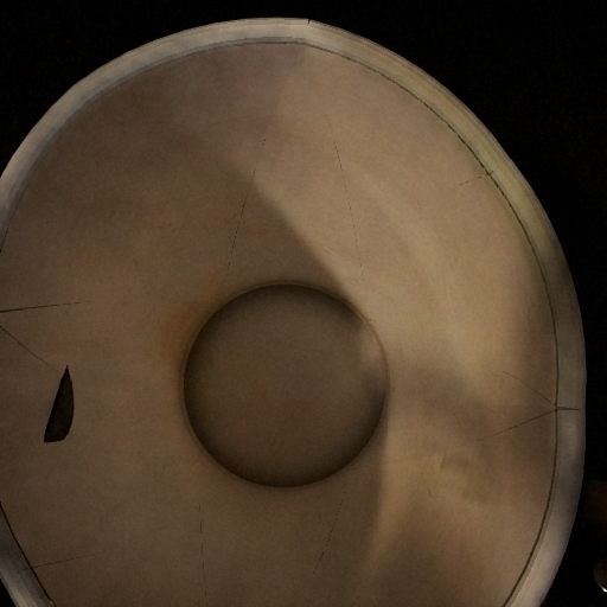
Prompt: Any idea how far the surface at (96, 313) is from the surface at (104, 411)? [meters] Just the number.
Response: 0.019

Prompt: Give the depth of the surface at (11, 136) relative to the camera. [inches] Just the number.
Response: 8.2

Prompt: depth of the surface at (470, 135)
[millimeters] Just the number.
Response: 88

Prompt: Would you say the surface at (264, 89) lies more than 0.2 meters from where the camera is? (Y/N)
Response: N.

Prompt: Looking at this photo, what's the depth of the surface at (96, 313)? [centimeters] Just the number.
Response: 12.1

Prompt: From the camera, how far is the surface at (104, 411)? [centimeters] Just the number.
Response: 12.4

